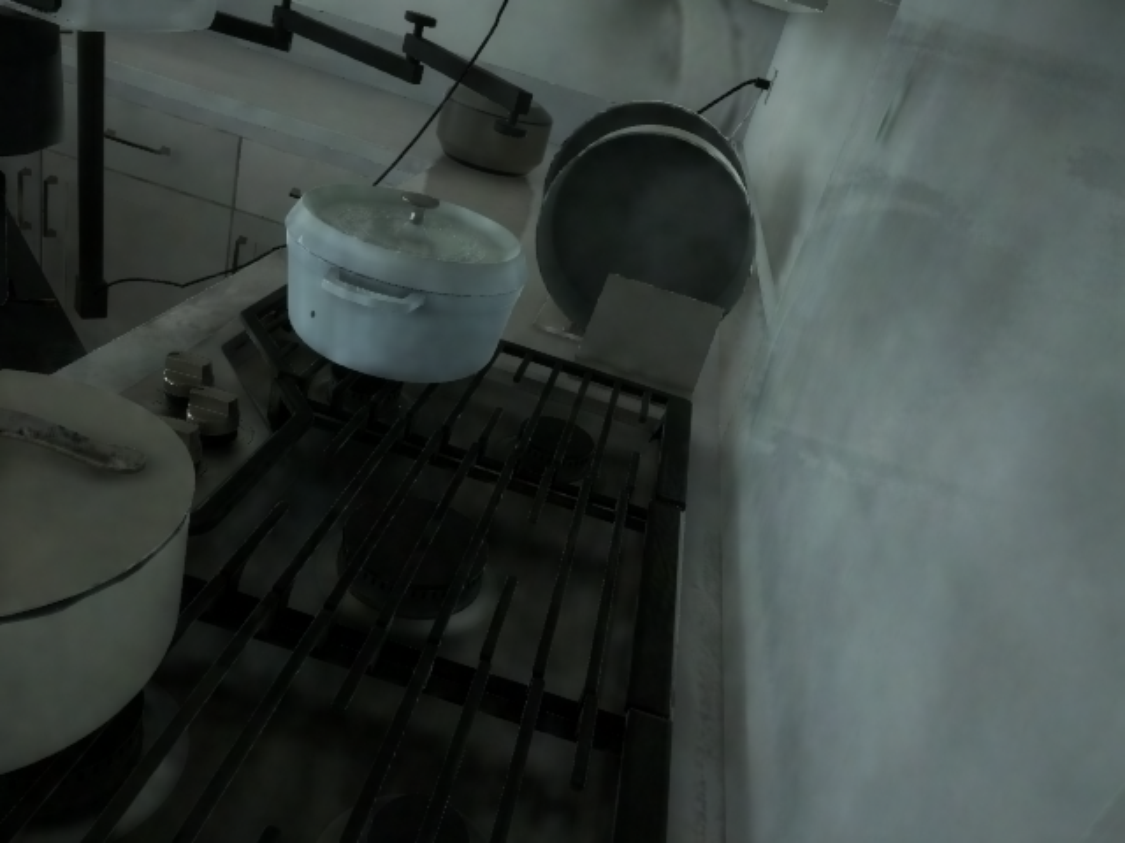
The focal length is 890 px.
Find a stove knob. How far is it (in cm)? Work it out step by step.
Location: (176, 383)
Opposite edges: (163, 374), (212, 374)
Span in pixels = 212 - 163 = 49 px
Actual span ≈ 4.2 cm
Distance = focal length * actual span / span in pixels = 890 * 4.2 / 49 = 76.3 cm
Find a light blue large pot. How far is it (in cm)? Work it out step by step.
Location: (364, 331)
Opposite edges: (288, 293), (497, 343)
Span in pixels = sqrt((497 - 288)^2 + (343 - 293)^2) = 215 px
Actual span ≈ 20.6 cm
Distance = focal length * actual span / span in pixels = 890 * 20.6 / 215 = 85.3 cm
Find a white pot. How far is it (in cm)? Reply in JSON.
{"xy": [71, 698], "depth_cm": 39.0}
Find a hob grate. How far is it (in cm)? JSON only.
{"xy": [635, 780], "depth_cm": 50.7}
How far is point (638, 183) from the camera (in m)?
1.231
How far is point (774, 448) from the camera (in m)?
0.758
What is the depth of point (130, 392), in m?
0.791
